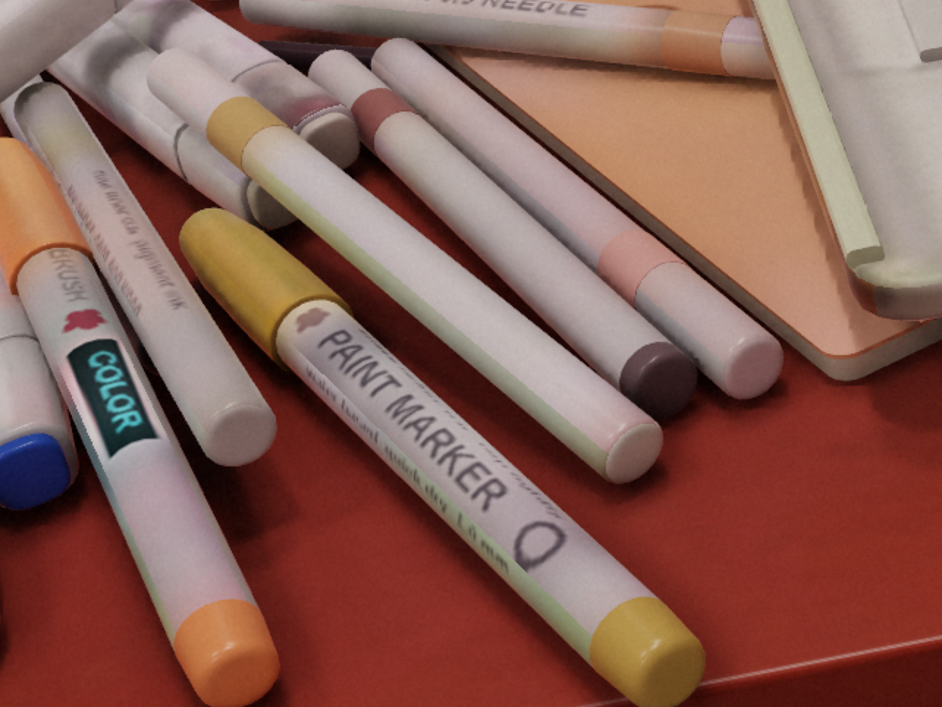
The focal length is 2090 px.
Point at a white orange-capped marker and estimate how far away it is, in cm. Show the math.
Pixel: (170, 524)
Edge pixels: (82, 440), (159, 403)
Span in the image = √((159 - 82)² + (440 - 403)²) = 85 px
Actual span ≈ 1.1 cm
Distance = focal length × actual span / span in the image = 2090 × 1.1 / 85 = 27.0 cm
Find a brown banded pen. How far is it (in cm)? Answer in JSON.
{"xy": [465, 187], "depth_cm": 33.1}
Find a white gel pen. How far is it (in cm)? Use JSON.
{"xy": [474, 16], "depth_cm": 37.7}
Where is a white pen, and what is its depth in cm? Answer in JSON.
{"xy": [204, 374], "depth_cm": 27.8}
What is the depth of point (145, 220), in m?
0.322
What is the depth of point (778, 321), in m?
0.297
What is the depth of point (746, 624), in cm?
24.9
